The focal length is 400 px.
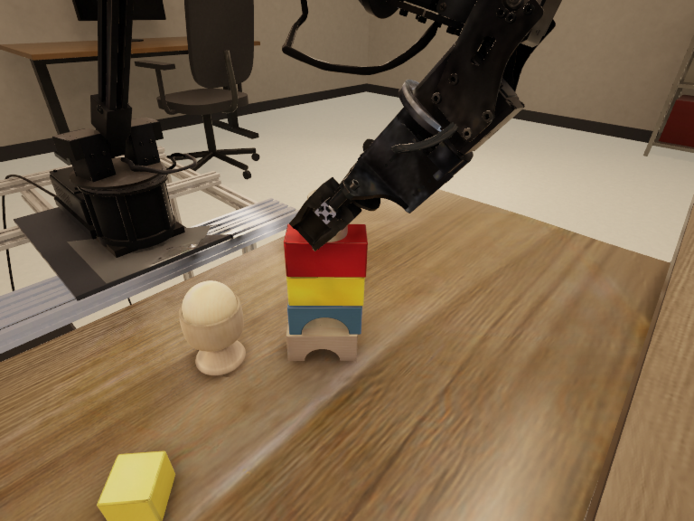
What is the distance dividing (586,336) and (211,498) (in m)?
0.35

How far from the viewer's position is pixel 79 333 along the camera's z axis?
1.236 ft

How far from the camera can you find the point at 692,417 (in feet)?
0.51

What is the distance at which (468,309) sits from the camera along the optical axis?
0.41 meters

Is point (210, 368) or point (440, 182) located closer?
point (440, 182)

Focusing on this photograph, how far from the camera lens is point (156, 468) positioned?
0.789ft

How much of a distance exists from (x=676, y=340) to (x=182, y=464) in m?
0.30

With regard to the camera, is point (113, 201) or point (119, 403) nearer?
point (119, 403)

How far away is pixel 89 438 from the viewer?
0.941 ft

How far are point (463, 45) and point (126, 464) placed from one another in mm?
298

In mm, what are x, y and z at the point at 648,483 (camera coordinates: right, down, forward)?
(100, 74, 134)

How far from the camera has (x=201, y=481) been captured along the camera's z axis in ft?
0.86

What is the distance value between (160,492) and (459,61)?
0.29 m

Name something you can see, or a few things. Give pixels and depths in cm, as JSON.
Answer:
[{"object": "yellow block", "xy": [323, 295], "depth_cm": 31.6}, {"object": "yellow cube", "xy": [147, 483], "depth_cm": 23.3}, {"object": "blue block", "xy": [308, 313], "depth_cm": 32.4}, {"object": "wooden egg cup", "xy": [213, 353], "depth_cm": 33.7}]

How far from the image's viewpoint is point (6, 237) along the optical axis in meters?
0.52

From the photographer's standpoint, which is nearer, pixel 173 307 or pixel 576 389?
pixel 576 389

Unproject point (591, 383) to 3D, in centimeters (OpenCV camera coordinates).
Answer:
(20.5, 10.2, 33.5)

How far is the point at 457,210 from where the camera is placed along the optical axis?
2.015 ft
